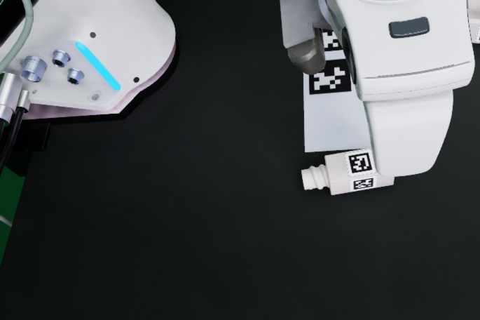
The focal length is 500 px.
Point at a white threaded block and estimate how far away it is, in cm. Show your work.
Position in the image: (352, 168)
Edges: (343, 152), (350, 192)
Size in the image = sqrt((350 - 343)^2 + (192 - 152)^2) = 41 px
Physical size: about 4.1 cm
Depth = focal length * physical size / size in the image = 500 * 4.1 / 41 = 50.0 cm
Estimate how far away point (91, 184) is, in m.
0.550
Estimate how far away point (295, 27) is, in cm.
36.5
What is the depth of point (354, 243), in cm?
47.1
